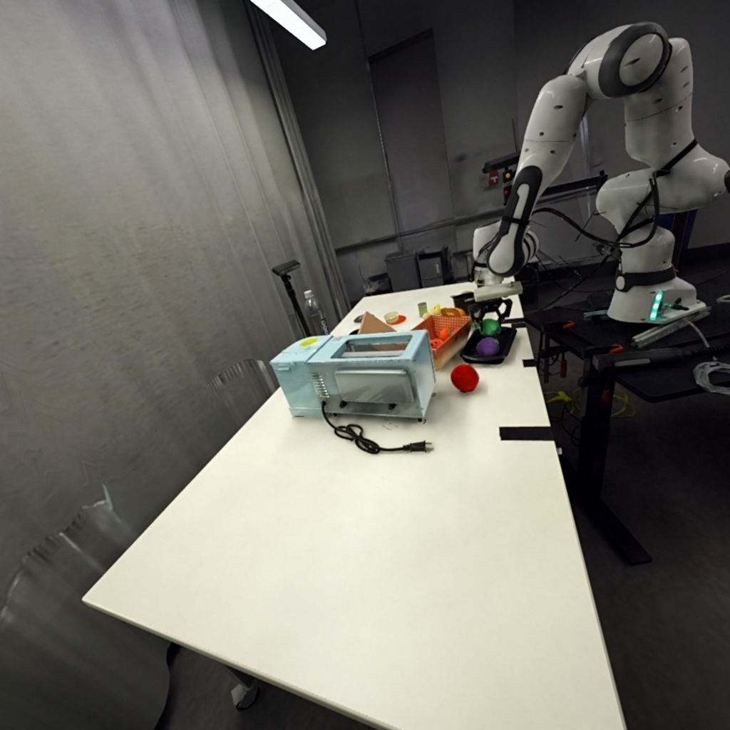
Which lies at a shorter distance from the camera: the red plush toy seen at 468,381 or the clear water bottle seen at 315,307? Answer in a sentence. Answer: Of the red plush toy seen at 468,381 and the clear water bottle seen at 315,307, the lower depth value goes to the red plush toy.
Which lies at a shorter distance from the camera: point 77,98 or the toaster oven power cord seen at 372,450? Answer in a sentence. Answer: Of point 77,98 and the toaster oven power cord seen at 372,450, the lower depth value goes to the toaster oven power cord seen at 372,450.
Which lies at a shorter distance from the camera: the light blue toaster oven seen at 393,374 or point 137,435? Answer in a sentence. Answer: Of the light blue toaster oven seen at 393,374 and point 137,435, the lower depth value goes to the light blue toaster oven seen at 393,374.
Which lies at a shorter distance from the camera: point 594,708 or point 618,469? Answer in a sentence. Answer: Of point 594,708 and point 618,469, the lower depth value goes to point 594,708.
